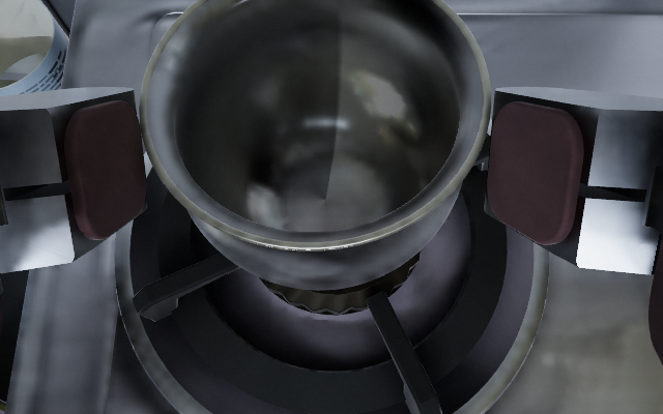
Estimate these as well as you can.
Prompt: What's the depth to the small steel pot near 387,109 in centimetres? Tell me briefly.
Response: 20.7 cm or so.

Prompt: Of the two, pixel 659,140 and the stove burner near 383,383, which one is farther back? Tell me briefly.
Response: The more distant is the stove burner near 383,383.

Prompt: farther from camera: pixel 49,316 than pixel 199,3? (Y/N)
Response: Y.

Prompt: How far apart are the stove burner near 383,383 and the small steel pot near 387,109 in real space, point to point in centimetres? Tell me briefly.
Response: Close to 11.6 cm.

